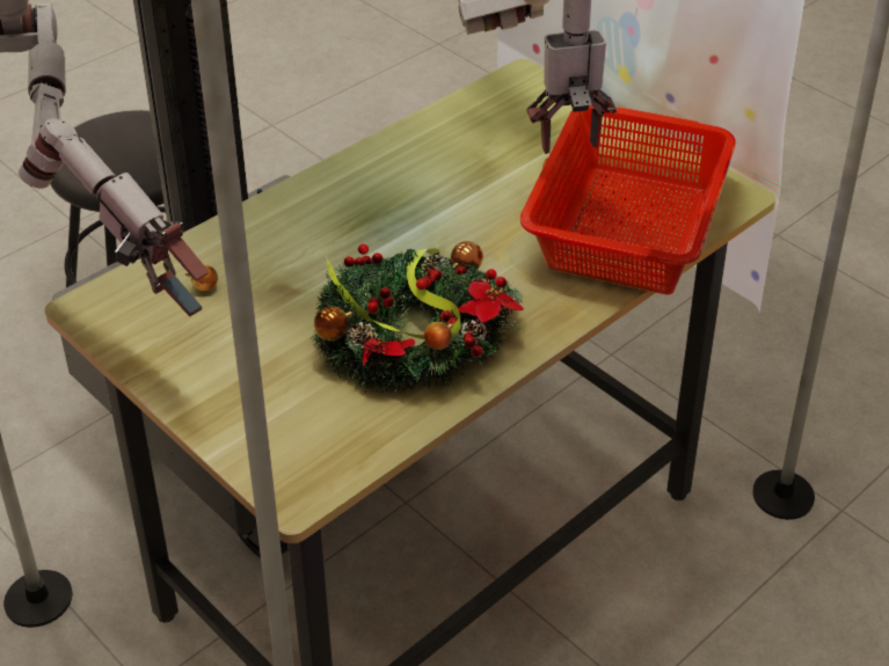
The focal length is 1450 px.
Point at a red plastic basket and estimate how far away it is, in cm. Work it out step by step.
Pixel: (554, 233)
Edges: (542, 169), (711, 222)
Apparent size = √((711 - 542)² + (222 - 169)²) = 177 px
True size ≈ 27.8 cm
Depth = focal length · true size / apparent size = 1450 · 27.8 / 177 = 227.7 cm
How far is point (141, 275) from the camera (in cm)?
221.7
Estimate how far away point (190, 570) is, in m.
2.682
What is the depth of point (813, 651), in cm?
256.0
